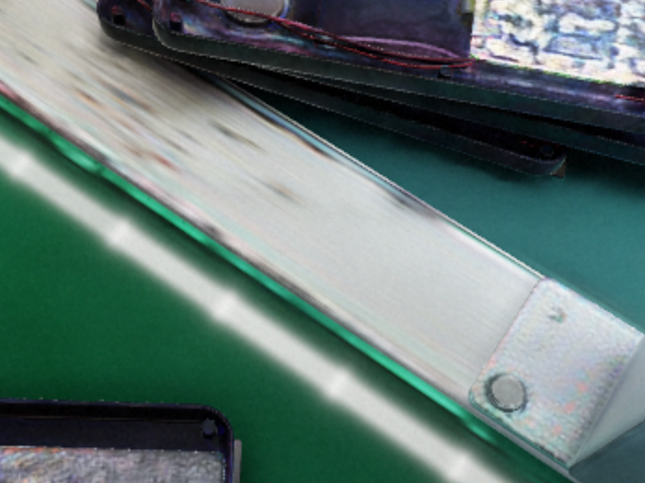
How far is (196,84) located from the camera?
24.7cm

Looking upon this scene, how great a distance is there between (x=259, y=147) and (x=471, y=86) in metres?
0.059

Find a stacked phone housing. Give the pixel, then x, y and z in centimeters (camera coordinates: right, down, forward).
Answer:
(409,34), at (2.3, -5.4, 23.0)

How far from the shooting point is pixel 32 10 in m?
0.254

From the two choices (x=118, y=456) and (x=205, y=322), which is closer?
(x=118, y=456)

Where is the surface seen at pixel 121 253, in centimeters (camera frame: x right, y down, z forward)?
(-5.2, 0.3, 22.7)

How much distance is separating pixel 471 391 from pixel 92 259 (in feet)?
0.329

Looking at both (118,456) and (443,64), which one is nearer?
(118,456)

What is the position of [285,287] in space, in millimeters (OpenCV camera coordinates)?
(-10, 12, 225)

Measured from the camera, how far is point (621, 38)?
0.233 metres

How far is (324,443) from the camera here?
0.210m

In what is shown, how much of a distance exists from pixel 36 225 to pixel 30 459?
0.208 ft

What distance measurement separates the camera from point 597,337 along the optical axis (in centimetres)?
22.0

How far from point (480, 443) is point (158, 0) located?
0.136 meters

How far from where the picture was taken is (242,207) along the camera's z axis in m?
0.231

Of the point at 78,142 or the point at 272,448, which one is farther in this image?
the point at 78,142

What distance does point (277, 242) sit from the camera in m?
0.227

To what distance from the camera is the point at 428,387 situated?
0.218m
